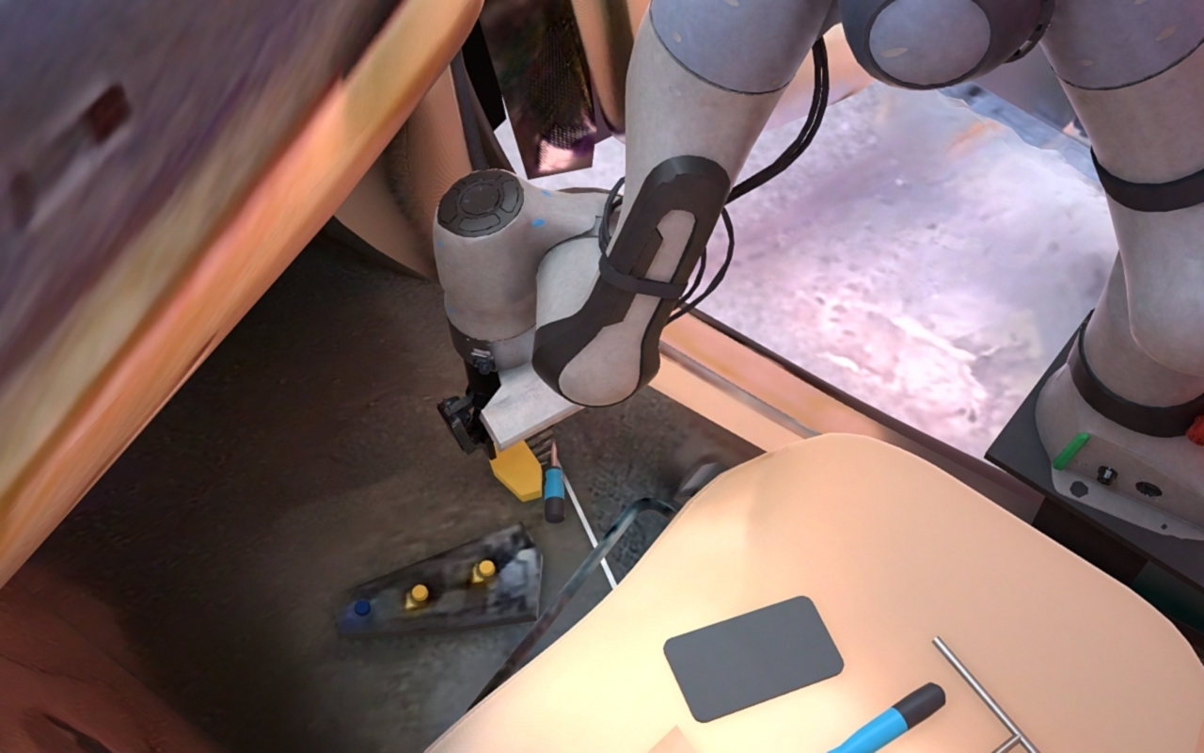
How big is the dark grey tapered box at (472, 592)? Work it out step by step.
Physical size ≈ 18.7 cm
Edge pixels: (356, 638), (541, 566)
Apparent size = √((541 − 356)² + (638 − 566)²) = 199 px
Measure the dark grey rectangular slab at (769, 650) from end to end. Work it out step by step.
Physical size ≈ 12.1 cm
Edge pixels: (678, 684), (827, 630)
Apparent size = √((827 − 678)² + (684 − 630)²) = 158 px
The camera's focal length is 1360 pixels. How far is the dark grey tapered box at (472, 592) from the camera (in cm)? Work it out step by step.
Depth = focal length × physical size ÷ apparent size = 1360 × 18.7 ÷ 199 = 127.8 cm
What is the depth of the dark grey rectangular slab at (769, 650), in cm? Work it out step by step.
Depth = focal length × physical size ÷ apparent size = 1360 × 12.1 ÷ 158 = 104.2 cm
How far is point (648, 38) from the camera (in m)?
0.907
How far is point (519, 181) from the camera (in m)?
1.070
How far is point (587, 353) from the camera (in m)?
1.029
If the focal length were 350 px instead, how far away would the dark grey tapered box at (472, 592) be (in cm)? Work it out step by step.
Depth = focal length × physical size ÷ apparent size = 350 × 18.7 ÷ 199 = 32.9 cm
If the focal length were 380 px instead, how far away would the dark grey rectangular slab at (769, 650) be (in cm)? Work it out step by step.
Depth = focal length × physical size ÷ apparent size = 380 × 12.1 ÷ 158 = 29.1 cm
